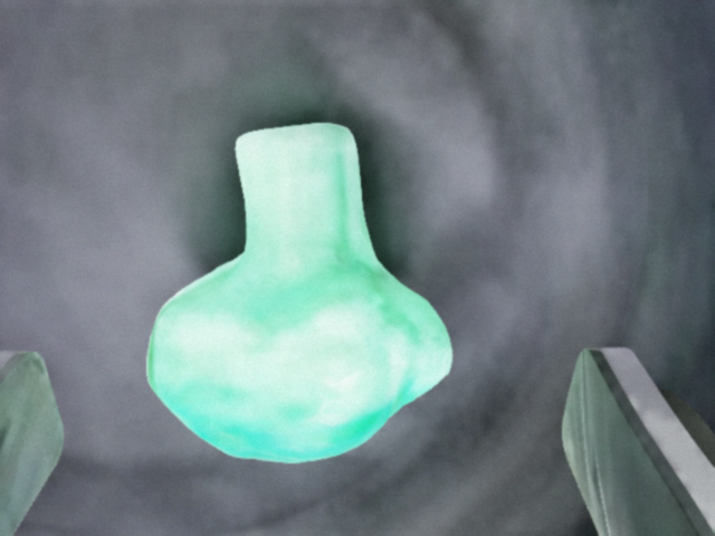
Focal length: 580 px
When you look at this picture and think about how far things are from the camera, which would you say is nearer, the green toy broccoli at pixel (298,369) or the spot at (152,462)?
The green toy broccoli at pixel (298,369)
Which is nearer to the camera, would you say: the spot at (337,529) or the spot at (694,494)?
The spot at (694,494)
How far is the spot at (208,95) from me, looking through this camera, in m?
~0.113 m
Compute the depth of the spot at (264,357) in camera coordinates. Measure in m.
~0.088 m
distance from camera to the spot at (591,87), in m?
~0.114 m
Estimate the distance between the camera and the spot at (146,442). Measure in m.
~0.149 m
